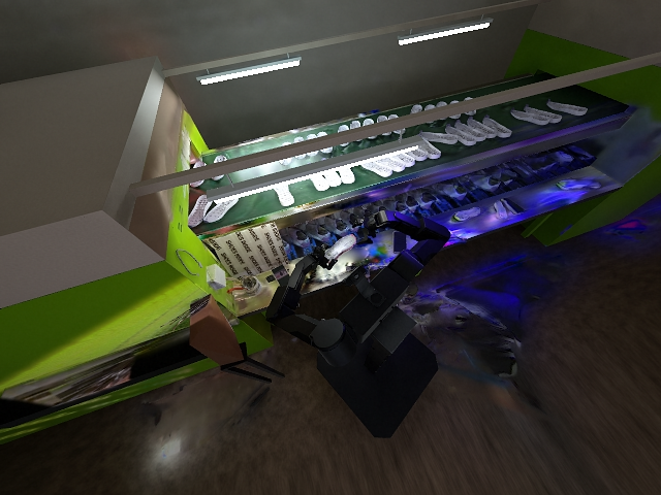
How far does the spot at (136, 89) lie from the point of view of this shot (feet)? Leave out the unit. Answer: 3.3
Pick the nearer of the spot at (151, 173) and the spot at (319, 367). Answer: spot at (151, 173)
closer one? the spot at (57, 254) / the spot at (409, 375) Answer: spot at (57, 254)
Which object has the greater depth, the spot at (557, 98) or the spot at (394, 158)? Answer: spot at (557, 98)
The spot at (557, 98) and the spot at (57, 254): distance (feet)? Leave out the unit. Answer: 9.0
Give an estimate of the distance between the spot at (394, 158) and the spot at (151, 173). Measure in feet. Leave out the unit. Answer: 3.8
